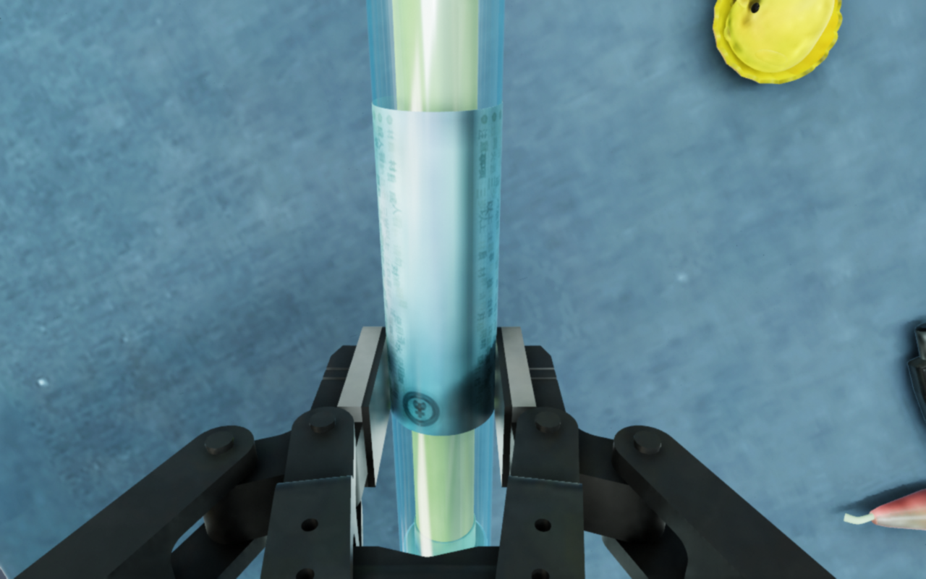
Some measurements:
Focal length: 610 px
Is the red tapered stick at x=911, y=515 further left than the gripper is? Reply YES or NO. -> NO
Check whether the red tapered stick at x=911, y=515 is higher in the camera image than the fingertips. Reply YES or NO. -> NO
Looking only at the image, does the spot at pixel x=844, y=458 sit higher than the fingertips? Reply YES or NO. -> NO
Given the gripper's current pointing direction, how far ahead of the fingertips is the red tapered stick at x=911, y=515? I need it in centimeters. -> approx. 6.3 centimeters
